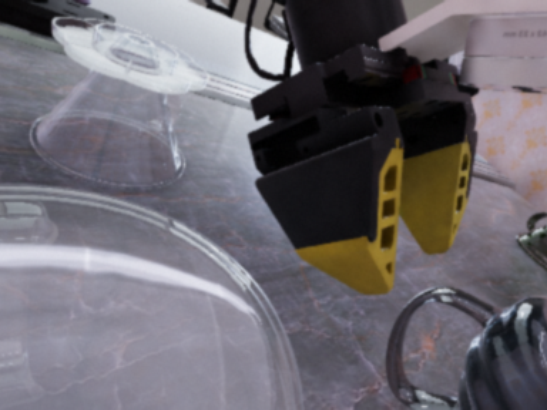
depth of the clear dripper at (118, 128) ... 26.9 centimeters.
farthest of the surface at (281, 147) and the surface at (238, 151) ... The surface at (238, 151).
greater camera distance (the surface at (348, 262), the surface at (39, 100)) ... The surface at (39, 100).
farther one between the surface at (13, 34) and the surface at (80, 3) ... The surface at (80, 3).
